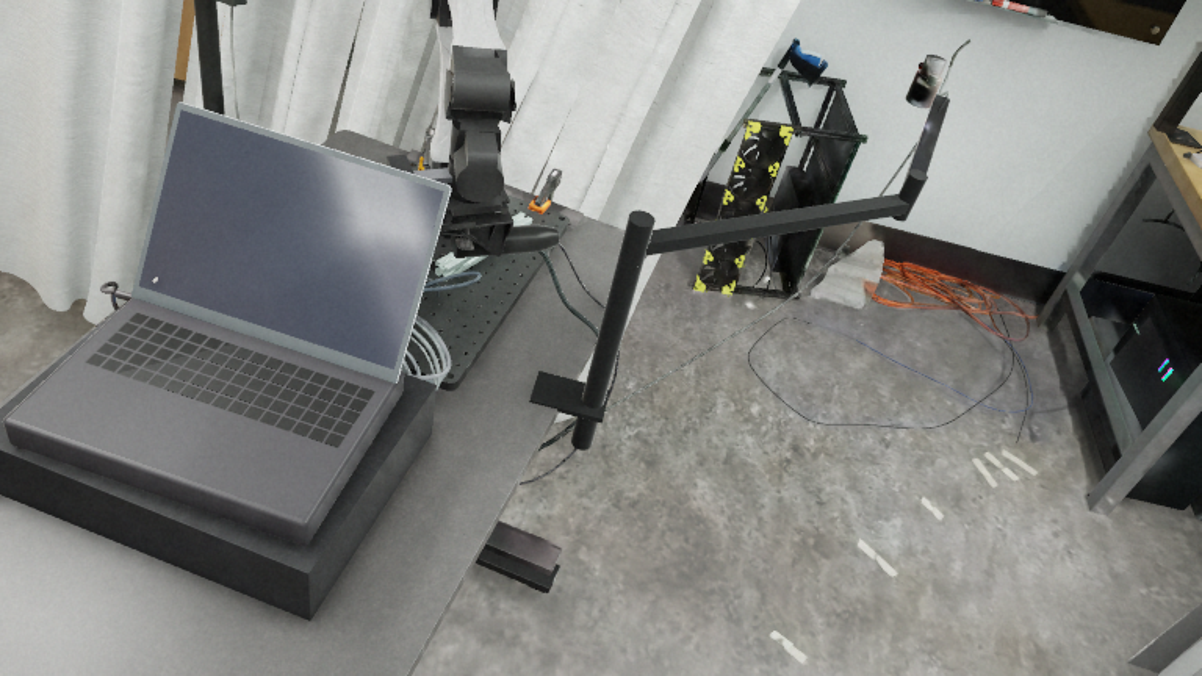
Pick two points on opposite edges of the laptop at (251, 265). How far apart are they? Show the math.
Actual span ≈ 42.5 cm
Edge pixels: (170, 500), (296, 137)
Span in pixels = √((296 - 170)² + (500 - 137)²) = 384 px
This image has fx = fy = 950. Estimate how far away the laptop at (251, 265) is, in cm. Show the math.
Depth = focal length · actual span / span in pixels = 950 · 42.5 / 384 = 105.1 cm
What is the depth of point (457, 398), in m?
1.292
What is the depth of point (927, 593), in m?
2.410
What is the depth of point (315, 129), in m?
2.028
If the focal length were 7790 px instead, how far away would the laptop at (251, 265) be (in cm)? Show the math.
Depth = focal length · actual span / span in pixels = 7790 · 42.5 / 384 = 862.2 cm
